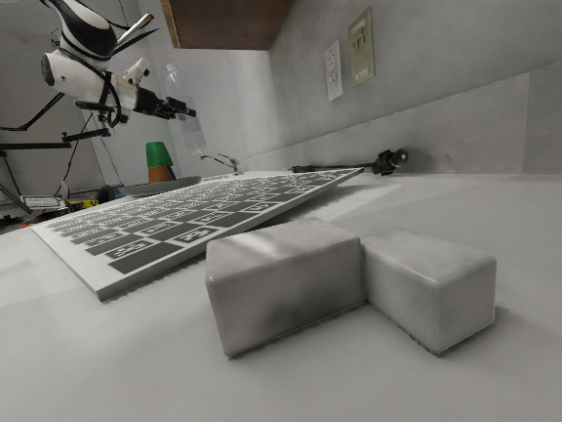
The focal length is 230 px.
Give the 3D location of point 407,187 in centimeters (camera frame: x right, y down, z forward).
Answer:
(15.0, -2.8, 25.8)

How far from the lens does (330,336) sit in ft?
0.212

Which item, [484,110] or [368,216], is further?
[484,110]

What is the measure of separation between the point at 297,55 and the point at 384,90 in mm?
434

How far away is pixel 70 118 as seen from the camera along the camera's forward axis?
7.058ft

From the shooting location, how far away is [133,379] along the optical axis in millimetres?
65

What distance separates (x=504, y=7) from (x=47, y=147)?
1.659m

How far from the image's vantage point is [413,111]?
0.344m

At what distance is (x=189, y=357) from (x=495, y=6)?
40.7 centimetres

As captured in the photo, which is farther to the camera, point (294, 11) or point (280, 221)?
point (294, 11)

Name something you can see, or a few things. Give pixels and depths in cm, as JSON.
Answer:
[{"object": "green cup", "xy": [155, 157], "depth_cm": 79.5}, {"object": "water bottle", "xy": [192, 125], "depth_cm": 84.1}, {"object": "checkerboard calibration board", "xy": [173, 222], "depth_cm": 21.3}, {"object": "black clamp", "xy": [387, 161], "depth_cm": 36.0}, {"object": "small blocks", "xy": [382, 264], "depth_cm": 6.2}, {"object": "cupboard door", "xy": [166, 11], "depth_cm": 68.4}]

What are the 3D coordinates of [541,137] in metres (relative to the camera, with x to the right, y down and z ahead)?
(0.261, -0.073, 0.206)

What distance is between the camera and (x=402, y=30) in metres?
0.350

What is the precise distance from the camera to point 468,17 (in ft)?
0.849

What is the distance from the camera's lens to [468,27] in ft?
0.856

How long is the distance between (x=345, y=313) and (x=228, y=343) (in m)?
0.036

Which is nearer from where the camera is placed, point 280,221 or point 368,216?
point 368,216

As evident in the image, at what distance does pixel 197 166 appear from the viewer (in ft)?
7.610
